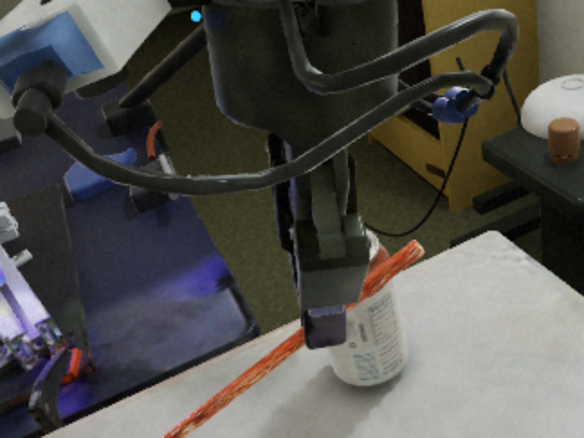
Which is the closer of the two, the orange straw @ <213, 408> or the small jar @ <557, 128>?
It's the orange straw.
The spot at <532, 125> nearer to the lens than the spot at <145, 354>?
no
What's the distance to the spot at <260, 229> from the camera position?
Somewhere near 221.7 cm.
How far does the camera sit from the spot at <489, 393>?
The depth is 49.9 cm.
Which has more distance from the camera: the spot at <287, 100> or the spot at <368, 217>?
My answer is the spot at <368, 217>.
Estimate depth: the spot at <303, 29>.
Its depth is about 24.0 cm.
